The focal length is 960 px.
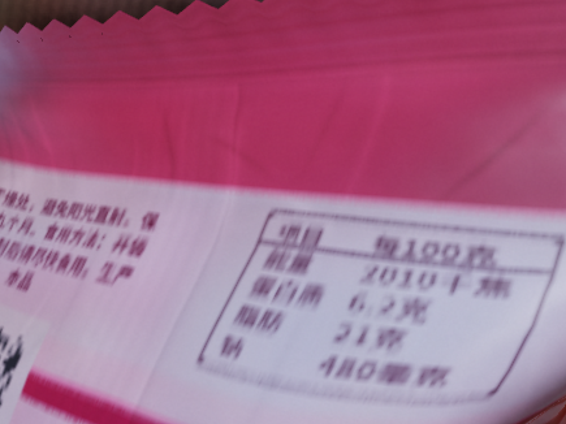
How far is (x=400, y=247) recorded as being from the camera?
0.289 ft

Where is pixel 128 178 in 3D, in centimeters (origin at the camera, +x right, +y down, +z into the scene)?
(-1.8, -0.4, 11.1)

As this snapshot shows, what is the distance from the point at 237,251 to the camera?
98mm

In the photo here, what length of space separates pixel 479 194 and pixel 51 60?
6.0 cm

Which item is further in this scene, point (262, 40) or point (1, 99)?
point (1, 99)

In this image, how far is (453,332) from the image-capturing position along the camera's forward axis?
8.2 centimetres

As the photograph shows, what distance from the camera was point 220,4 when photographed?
130 mm

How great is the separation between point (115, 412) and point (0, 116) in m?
0.05

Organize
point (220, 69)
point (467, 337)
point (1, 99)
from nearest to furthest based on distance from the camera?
point (467, 337), point (220, 69), point (1, 99)

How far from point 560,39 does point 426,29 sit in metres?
0.01

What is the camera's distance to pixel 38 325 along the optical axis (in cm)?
11.0

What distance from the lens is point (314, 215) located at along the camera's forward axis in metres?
0.09

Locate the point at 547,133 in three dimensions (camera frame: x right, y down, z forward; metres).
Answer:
(0.024, -0.007, 0.084)

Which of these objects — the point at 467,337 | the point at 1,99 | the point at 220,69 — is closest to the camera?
the point at 467,337

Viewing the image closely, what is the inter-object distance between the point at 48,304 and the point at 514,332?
0.06 metres

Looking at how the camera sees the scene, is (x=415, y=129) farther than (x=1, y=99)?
No

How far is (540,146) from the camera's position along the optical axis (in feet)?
0.28

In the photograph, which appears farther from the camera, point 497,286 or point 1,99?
point 1,99

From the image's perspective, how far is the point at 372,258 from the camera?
0.09 m

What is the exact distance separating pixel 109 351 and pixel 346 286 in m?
0.03

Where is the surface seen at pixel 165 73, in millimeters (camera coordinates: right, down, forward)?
(-13, -16, 109)

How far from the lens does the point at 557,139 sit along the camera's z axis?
84mm
